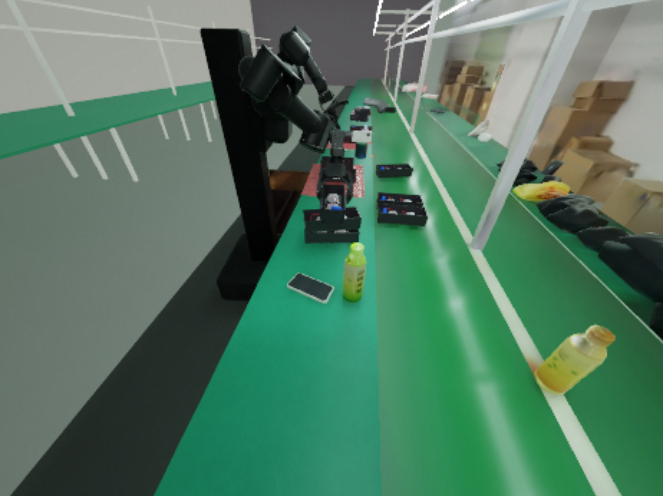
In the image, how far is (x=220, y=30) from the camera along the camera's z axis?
1.045m

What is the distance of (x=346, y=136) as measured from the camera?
226.0cm

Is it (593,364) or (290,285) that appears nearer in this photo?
(593,364)

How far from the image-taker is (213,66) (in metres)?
1.113

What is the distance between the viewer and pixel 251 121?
3.983 ft

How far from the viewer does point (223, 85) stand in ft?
3.775

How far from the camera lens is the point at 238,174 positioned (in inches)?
54.48

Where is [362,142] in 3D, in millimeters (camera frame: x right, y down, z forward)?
(232, -782, 1934)

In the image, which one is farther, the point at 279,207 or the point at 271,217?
the point at 279,207

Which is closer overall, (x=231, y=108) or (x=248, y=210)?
(x=231, y=108)

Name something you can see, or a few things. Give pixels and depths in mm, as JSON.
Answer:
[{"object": "green tea bottle", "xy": [352, 268], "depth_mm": 718}, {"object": "black speaker housing", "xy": [415, 218], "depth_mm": 1161}]

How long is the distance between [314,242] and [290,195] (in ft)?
3.392

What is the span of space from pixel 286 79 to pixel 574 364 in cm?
101.6

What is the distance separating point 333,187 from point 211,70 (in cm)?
72.2

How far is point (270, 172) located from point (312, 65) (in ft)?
3.191

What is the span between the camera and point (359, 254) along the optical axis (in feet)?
2.303

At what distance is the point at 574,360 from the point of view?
0.516 m

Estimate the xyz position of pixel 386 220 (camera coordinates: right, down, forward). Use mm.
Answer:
(256, -127, 1185)
